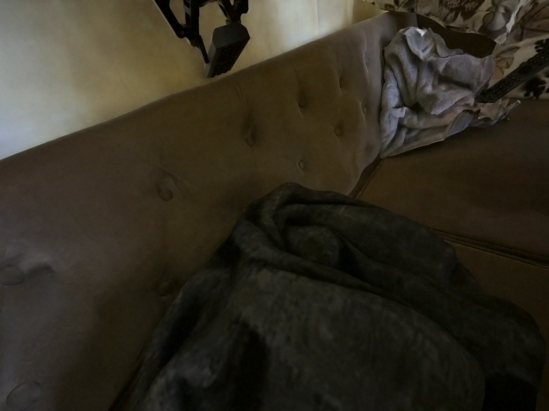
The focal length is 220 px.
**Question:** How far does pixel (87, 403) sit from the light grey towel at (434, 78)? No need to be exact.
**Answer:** about 96 centimetres

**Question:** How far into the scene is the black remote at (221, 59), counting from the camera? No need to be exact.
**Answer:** about 36 centimetres

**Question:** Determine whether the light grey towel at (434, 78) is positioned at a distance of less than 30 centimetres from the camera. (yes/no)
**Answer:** no

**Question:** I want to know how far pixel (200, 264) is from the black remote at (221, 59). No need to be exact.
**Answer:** about 32 centimetres

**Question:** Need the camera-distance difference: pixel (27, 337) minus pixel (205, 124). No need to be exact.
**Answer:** about -10 centimetres

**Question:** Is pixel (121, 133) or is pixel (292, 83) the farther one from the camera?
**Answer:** pixel (292, 83)

